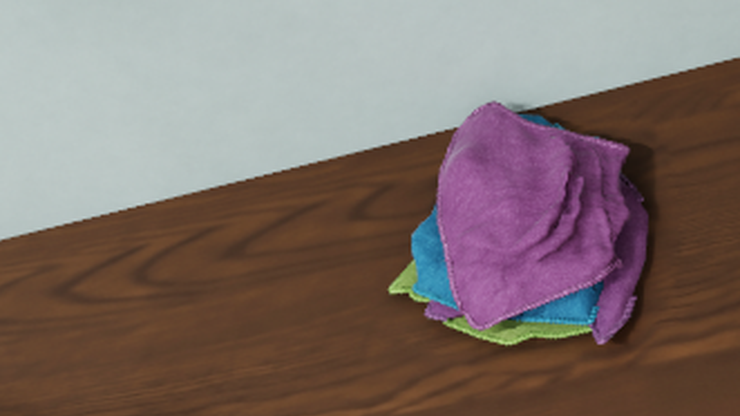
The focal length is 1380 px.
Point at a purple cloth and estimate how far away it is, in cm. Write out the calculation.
Location: (524, 224)
Endpoints: (436, 215), (629, 215)
Size in pixels = 629 - 436 = 193 px
True size ≈ 17.9 cm
Distance from the camera = focal length * true size / size in pixels = 1380 * 17.9 / 193 = 128.0 cm
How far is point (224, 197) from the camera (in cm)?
145.3
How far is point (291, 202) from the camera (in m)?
1.417
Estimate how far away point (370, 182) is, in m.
1.399
